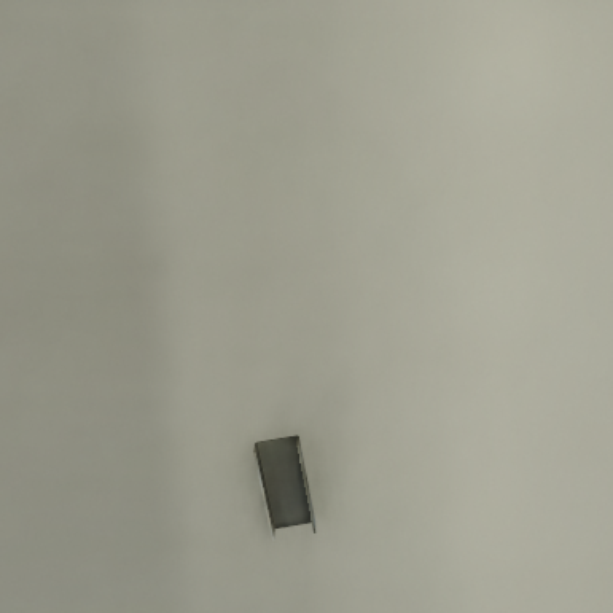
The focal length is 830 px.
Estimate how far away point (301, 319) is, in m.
0.167
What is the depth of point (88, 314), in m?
0.163
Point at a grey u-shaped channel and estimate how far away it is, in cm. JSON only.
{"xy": [271, 457], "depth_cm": 17.5}
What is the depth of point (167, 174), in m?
0.156
